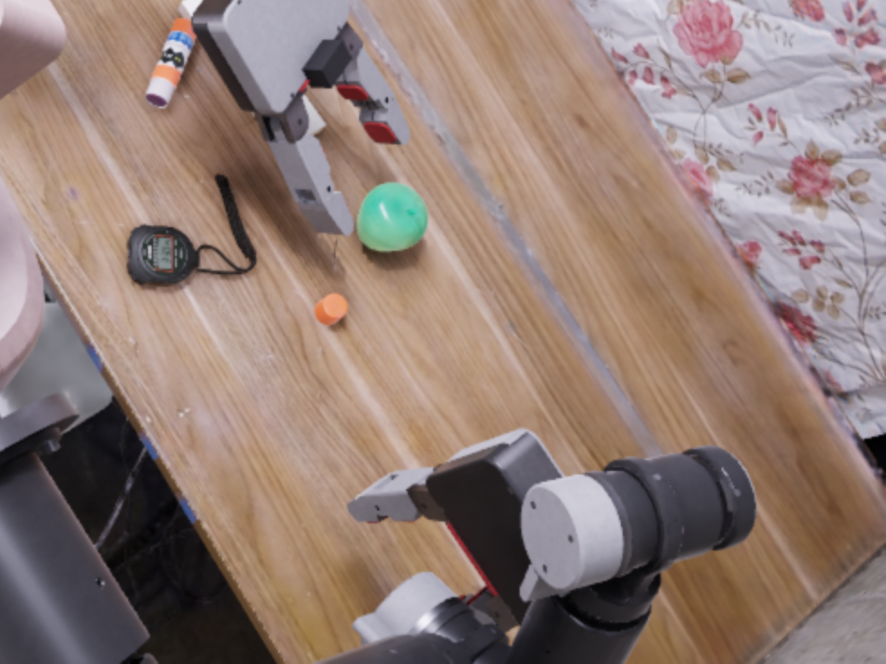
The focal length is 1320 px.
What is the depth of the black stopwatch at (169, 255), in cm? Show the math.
True size ≈ 7.2 cm
Edge pixels: (128, 255), (199, 255)
Size in the image = 199 − 128 = 71 px
Distance = focal length × true size ÷ size in the image = 1320 × 7.2 ÷ 71 = 133.9 cm
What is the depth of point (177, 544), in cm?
210.9
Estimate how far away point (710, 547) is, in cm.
73.9
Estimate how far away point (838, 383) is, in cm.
156.6
